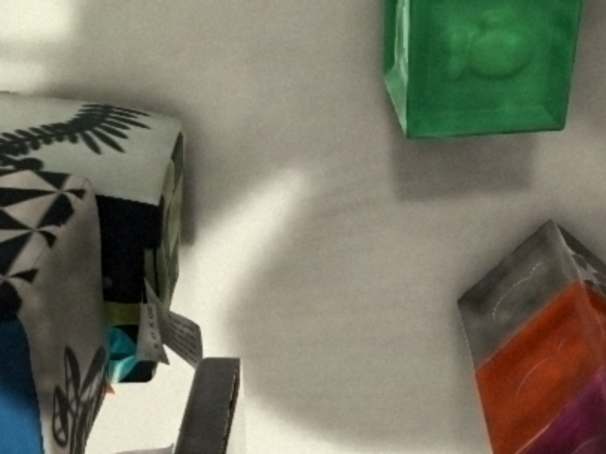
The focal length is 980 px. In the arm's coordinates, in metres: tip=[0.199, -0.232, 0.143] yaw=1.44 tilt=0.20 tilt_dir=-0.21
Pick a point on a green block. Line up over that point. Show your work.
Green block: at (489, 3)
Going straight down, the gripper lands at: (414, 77)
Gap right in the picture ≈ 0.022 m
Gap up in the picture ≈ 0.022 m
Picture right, in the arm's axes = (cos(yaw), sin(yaw)) = (cos(1.44), sin(1.44)) = (0.130, 0.991)
Picture up, in the arm's axes = (-sin(yaw), cos(yaw)) = (-0.991, 0.130)
Move = gap right × picture right + gap up × picture up = 0.022 × (0.130, 0.991) + 0.022 × (-0.991, 0.130) = (-0.019, 0.025) m
New position = tip + move = (0.199, -0.232) + (-0.019, 0.025) = (0.180, -0.207) m
Length of the move = √((-0.019)² + 0.025²) = 0.031 m
Lined up to begin with (within 0.02 m)? 0.031 ≥ 0.02, so no
